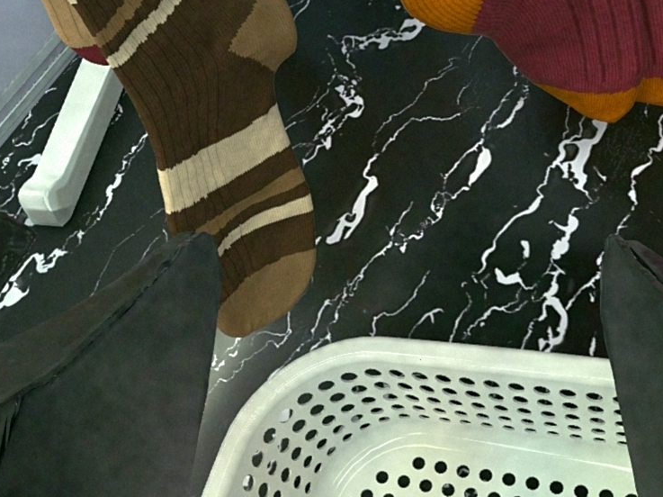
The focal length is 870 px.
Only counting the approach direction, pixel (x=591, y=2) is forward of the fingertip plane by 22 centimetres.
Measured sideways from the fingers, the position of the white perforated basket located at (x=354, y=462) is 2 centimetres to the left.
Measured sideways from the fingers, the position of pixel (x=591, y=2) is 8 centimetres to the right.
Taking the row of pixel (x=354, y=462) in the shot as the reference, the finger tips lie above it.
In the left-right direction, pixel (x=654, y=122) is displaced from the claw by 15 centimetres to the right.
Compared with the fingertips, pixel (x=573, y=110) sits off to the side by 11 centimetres to the right.
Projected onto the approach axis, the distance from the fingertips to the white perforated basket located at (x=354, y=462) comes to 8 centimetres.
